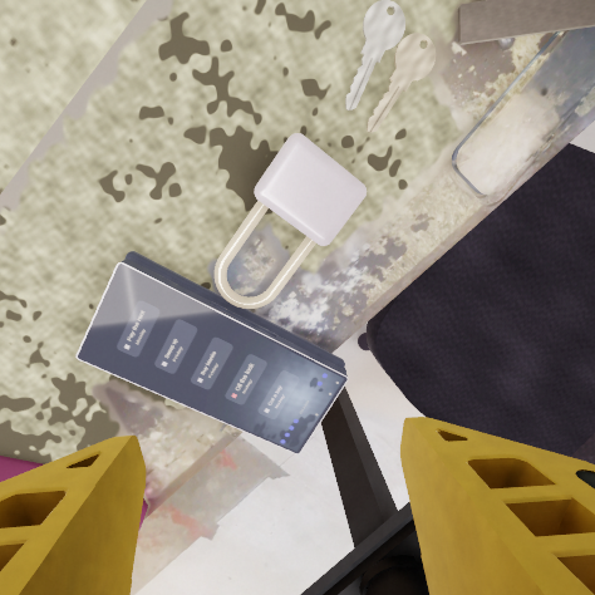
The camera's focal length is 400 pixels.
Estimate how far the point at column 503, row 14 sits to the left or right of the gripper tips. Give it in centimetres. Just about 14.1 cm to the right.
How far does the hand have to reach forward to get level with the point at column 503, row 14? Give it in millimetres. Close to 209 mm.
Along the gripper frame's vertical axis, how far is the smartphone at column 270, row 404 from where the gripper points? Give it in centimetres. Move the gripper 12.7 cm down.
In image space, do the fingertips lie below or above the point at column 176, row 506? The fingertips appear above the point at column 176, row 506 in the photo.
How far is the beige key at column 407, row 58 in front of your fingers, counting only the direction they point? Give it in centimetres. About 20.7 cm along the axis.
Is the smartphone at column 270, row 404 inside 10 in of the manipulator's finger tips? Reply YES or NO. YES
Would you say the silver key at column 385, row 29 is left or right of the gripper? I'm going with right.
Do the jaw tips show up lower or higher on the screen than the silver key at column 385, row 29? The jaw tips are lower in the frame.
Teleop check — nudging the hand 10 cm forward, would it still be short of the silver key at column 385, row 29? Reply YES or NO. YES
